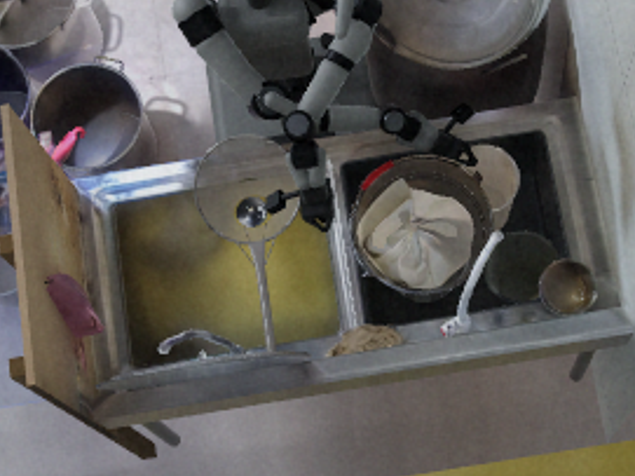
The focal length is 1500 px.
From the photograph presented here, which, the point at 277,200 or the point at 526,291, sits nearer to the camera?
the point at 277,200

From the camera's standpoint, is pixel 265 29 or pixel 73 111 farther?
pixel 73 111

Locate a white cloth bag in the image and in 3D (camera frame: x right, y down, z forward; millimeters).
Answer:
(429, 254), at (254, 37, 3388)

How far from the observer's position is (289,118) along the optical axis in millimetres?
3094

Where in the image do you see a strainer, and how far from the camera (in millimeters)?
[212, 172], 3558 millimeters

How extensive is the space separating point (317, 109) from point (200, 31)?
1.165 feet

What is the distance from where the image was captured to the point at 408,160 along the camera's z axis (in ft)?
11.23

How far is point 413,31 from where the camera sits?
340.5 centimetres

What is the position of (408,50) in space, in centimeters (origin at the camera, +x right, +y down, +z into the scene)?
(20.8, -42.6, 340.3)

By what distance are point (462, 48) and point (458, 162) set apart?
10.22 inches

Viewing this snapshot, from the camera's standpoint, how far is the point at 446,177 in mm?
3465

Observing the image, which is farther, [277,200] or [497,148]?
[497,148]

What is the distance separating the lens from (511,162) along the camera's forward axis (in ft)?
11.68

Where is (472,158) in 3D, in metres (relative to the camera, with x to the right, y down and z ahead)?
(0.362, -0.186, 3.507)

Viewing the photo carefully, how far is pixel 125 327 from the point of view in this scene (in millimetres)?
3512

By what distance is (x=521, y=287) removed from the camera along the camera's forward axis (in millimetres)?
3743

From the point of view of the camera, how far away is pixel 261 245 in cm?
353.1

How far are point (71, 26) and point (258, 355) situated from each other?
1.52 m

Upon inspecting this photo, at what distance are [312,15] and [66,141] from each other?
2.716 feet
